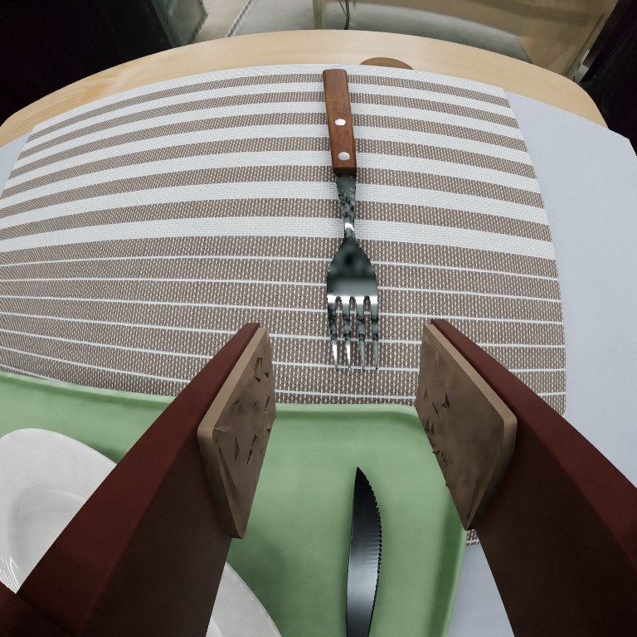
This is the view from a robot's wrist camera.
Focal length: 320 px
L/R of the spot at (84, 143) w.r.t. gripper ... left
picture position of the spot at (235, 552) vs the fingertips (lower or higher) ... lower
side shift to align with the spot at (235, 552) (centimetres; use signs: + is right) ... -4.7
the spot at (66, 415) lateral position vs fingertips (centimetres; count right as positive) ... -15.4
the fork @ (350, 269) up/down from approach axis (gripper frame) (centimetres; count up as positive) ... 1.1
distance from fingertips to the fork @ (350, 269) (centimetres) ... 8.3
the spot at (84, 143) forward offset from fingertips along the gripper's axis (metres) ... 0.149
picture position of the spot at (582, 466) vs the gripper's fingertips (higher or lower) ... lower
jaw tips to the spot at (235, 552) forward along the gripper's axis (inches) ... 0.7
